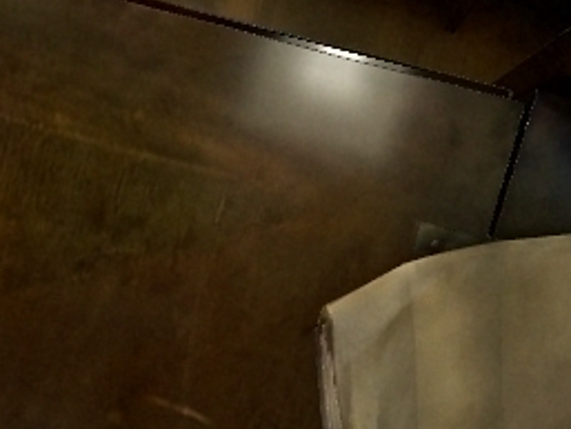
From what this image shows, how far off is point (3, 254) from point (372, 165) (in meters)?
0.17

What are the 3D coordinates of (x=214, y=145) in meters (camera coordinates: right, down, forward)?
(-0.027, -0.028, 0.181)

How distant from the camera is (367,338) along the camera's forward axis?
4.30 inches

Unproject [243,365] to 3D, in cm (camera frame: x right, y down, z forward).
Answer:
(-1.6, 6.5, 17.6)

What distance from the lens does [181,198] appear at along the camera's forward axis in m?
0.18

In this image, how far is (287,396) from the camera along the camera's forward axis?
172 millimetres

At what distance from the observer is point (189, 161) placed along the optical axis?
0.603 feet

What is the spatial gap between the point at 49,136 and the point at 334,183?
0.12 meters

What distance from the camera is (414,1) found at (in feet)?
3.11

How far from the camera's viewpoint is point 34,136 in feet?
0.65

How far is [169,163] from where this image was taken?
0.19 metres

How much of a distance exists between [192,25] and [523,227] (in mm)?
161

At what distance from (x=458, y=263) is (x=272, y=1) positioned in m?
0.98

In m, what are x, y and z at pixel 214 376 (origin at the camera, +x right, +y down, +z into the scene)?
(-0.028, 0.070, 0.179)

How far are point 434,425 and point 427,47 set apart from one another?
0.98 metres

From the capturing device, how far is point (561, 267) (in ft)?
0.48

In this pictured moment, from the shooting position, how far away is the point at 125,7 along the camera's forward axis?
0.628 ft
